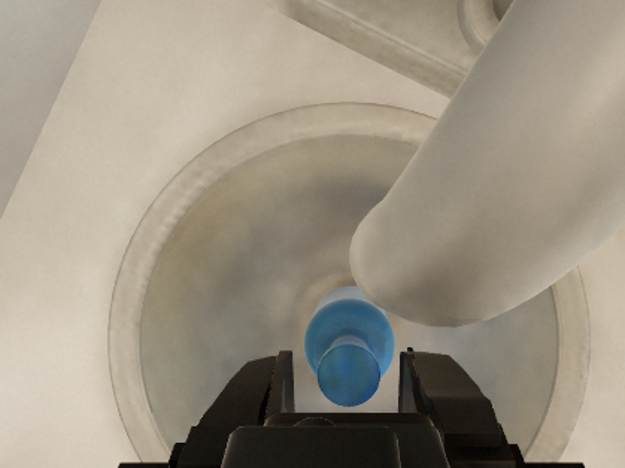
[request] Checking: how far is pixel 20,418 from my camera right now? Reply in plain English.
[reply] Somewhere near 21.1 cm.
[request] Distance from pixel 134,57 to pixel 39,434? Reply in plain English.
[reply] Estimated: 13.3 cm.
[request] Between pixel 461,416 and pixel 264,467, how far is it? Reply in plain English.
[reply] Close to 6.6 cm.
